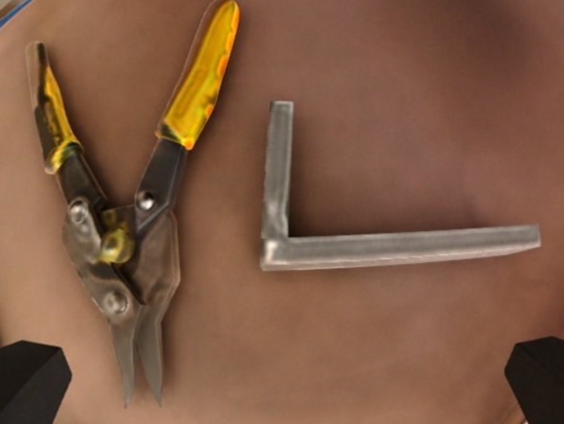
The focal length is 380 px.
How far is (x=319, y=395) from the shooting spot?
0.574 feet

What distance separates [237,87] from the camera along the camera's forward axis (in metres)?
0.213

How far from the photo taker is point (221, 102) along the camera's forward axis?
0.211 metres

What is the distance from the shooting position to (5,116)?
212 millimetres

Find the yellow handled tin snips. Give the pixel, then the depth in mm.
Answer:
[102,249], 171 mm

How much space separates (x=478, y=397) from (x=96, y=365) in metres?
0.211

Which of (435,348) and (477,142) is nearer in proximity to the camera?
(435,348)

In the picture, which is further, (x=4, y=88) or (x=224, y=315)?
(x=4, y=88)

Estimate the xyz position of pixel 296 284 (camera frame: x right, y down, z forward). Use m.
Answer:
(0.008, 0.037, 0.188)

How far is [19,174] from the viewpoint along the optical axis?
0.661ft

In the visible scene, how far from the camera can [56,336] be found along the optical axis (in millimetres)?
180

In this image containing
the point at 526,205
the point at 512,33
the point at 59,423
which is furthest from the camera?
the point at 512,33

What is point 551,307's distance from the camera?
0.183m

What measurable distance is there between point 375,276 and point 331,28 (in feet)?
0.516

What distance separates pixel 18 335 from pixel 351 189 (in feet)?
0.702

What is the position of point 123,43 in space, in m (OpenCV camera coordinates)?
(-0.108, -0.114, 0.223)

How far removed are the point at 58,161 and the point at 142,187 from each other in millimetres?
57

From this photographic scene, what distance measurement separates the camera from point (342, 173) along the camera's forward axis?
201 mm
